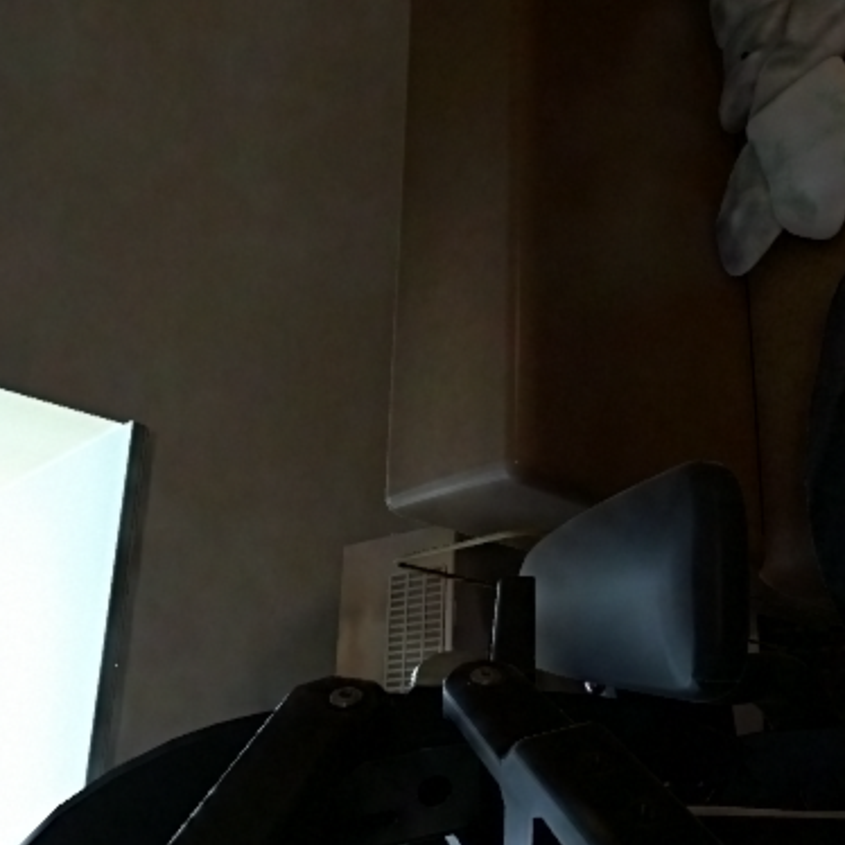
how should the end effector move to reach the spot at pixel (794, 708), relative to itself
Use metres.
0.133 right, 0.225 down and 0.332 forward

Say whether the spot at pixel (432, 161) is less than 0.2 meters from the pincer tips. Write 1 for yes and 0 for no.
0

